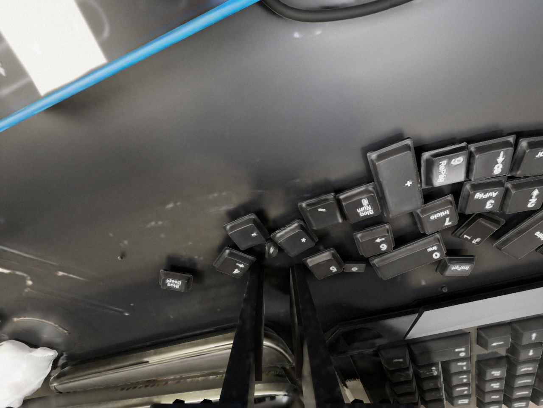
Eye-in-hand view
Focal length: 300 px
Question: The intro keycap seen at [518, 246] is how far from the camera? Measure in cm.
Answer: 15 centimetres

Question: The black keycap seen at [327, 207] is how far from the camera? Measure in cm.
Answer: 13 centimetres

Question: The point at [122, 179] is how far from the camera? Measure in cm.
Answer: 14 centimetres

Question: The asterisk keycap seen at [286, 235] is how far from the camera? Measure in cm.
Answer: 15 centimetres

